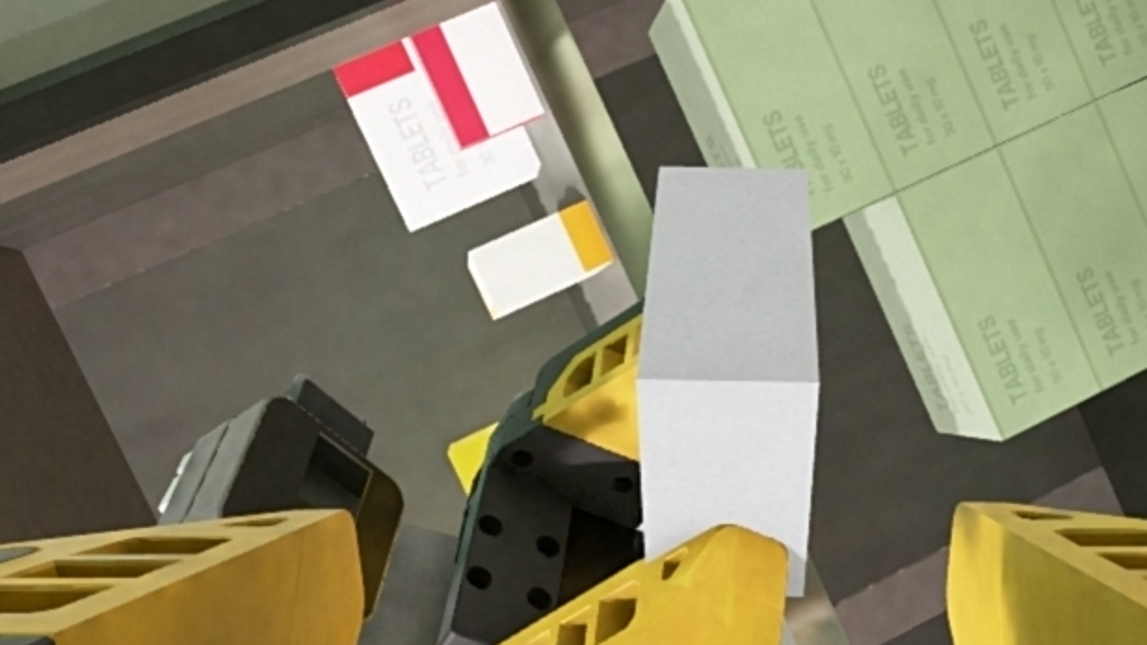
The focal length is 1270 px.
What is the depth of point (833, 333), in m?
0.992
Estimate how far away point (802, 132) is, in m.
0.654
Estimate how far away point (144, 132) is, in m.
0.505
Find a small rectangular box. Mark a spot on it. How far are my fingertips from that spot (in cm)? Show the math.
Where the fingertips would meet: pixel (659, 563), depth ≈ 14.7 cm
Small rectangular box: pixel (709, 229), depth ≈ 24.1 cm
Forward = object depth - fingertip depth = 24.1 - 14.7 = 9.4 cm
Right of the fingertips ≈ 0.6 cm
Down from the fingertips ≈ -4.9 cm
Straight-line distance = sqrt(forward^2 + right^2 + down^2) = sqrt(9.4^2 + 0.6^2 + (-4.9)^2) = 10.6 cm
